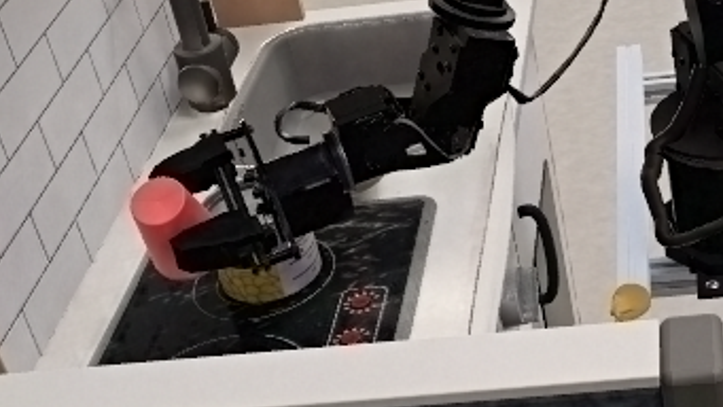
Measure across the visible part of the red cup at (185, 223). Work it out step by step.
True size ≈ 3.9 cm
Opposite edges: (144, 242), (209, 213)
Size in pixels = sqrt((209 - 144)^2 + (242 - 213)^2) = 71 px
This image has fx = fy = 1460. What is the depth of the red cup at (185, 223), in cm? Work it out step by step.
Distance = focal length * true size / size in pixels = 1460 * 3.9 / 71 = 80.2 cm
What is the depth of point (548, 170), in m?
1.27
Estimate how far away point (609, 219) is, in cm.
218.8
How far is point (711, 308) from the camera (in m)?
1.97
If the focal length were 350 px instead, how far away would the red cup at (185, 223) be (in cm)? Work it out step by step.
Distance = focal length * true size / size in pixels = 350 * 3.9 / 71 = 19.2 cm
